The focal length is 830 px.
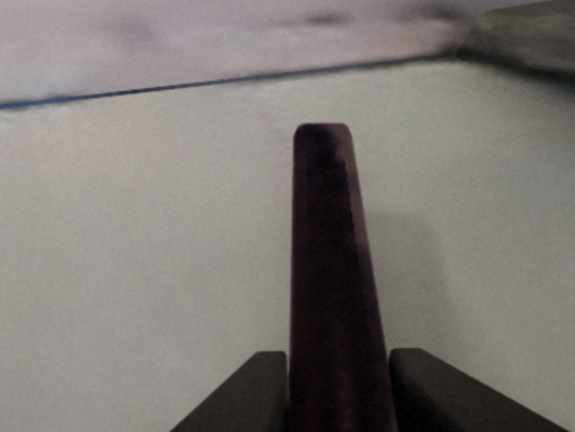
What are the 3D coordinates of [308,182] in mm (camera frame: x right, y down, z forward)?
(3, -5, 138)

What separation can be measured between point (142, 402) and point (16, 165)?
0.235 feet

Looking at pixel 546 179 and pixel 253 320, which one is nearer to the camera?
pixel 253 320

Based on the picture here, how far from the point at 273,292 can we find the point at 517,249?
0.047 m

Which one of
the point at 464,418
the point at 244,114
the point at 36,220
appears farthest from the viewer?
the point at 244,114

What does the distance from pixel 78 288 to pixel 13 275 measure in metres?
0.013

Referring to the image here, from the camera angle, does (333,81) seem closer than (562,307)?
No

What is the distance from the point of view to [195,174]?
0.174m

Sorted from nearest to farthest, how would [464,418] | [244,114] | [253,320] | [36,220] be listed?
[464,418] < [253,320] < [36,220] < [244,114]

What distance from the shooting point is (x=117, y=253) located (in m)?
0.155

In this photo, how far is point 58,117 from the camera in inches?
7.50

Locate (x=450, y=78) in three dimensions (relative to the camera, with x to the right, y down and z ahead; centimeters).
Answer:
(4.0, -3.4, 20.4)

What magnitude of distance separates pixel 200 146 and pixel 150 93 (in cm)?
2.6

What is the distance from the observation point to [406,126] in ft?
0.616

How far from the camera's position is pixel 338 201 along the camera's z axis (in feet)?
0.438

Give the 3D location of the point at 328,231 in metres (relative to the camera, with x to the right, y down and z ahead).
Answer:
(0.006, 0.002, 0.128)

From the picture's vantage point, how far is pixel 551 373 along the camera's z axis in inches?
5.19

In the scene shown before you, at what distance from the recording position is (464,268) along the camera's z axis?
0.151 meters

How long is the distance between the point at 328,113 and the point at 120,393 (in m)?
0.089

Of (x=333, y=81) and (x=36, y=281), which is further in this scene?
(x=333, y=81)

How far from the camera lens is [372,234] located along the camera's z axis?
0.521 feet

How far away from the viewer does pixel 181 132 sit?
0.610 ft
